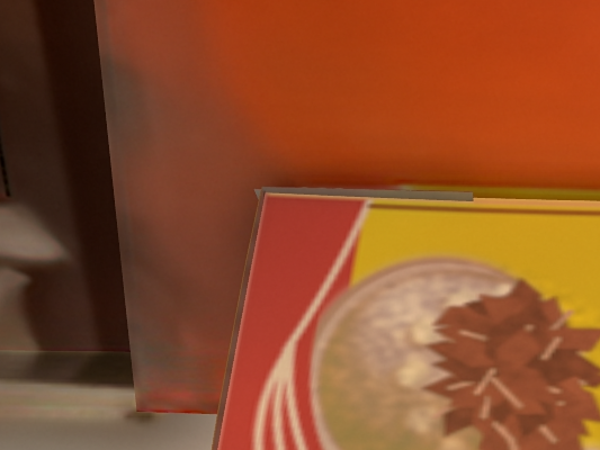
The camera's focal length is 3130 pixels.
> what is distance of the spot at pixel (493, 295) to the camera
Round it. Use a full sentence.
The spot at pixel (493, 295) appears at a camera distance of 72 centimetres.
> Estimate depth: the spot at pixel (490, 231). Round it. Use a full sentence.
The range from the camera to the spot at pixel (490, 231) is 74 centimetres.
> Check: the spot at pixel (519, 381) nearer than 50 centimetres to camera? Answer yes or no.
No.
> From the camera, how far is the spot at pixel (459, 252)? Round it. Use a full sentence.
The z-distance from the camera to the spot at pixel (459, 252) is 73 centimetres.
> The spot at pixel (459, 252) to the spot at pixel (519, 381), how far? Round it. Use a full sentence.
The segment joining the spot at pixel (459, 252) and the spot at pixel (519, 381) has a length of 5 centimetres.
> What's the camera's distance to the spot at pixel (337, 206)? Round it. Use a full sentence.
Relative to the camera, the spot at pixel (337, 206) sits at a depth of 75 centimetres.
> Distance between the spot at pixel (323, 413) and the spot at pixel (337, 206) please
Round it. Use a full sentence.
The direct distance between the spot at pixel (323, 413) and the spot at pixel (337, 206) works out to 7 centimetres.
